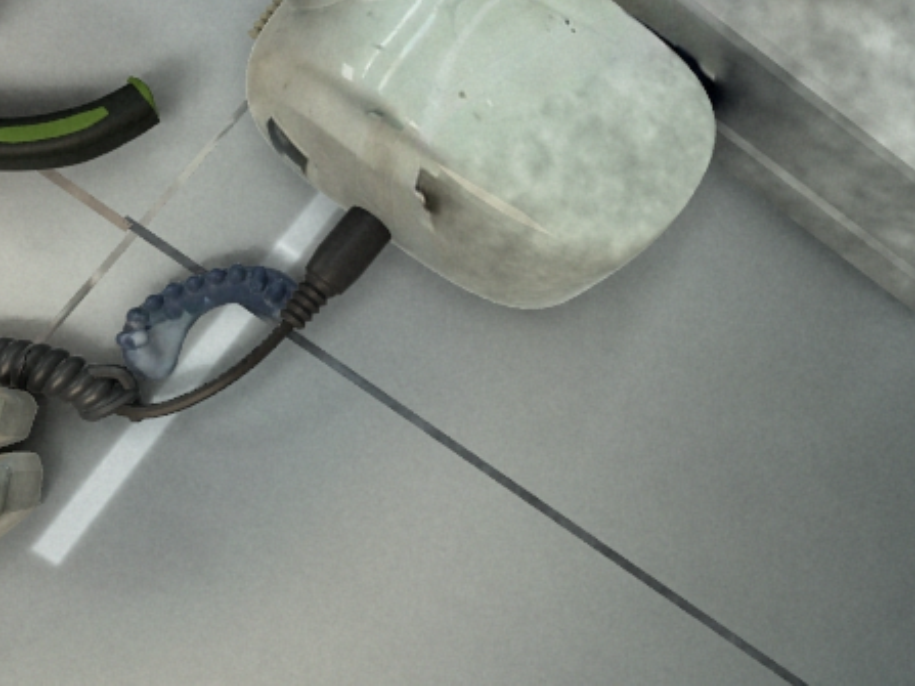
Would you mind estimating how wide the black cable plug at column 359, row 228 is?
1.6 centimetres
Find the distance between the black cable plug at column 359, row 228 and the coiled dark grey cord at column 15, row 359.
a. 6.4 centimetres
b. 10.7 centimetres
c. 29.6 centimetres
d. 17.8 centimetres
b
How far is the black cable plug at column 359, row 228 from me, looking through this camera?
a. 43.2 centimetres
b. 23.7 centimetres
b
Length of the black cable plug at column 359, row 228 (longest side)?
a. 4.3 centimetres
b. 7.8 centimetres
c. 14.1 centimetres
d. 2.4 centimetres
a
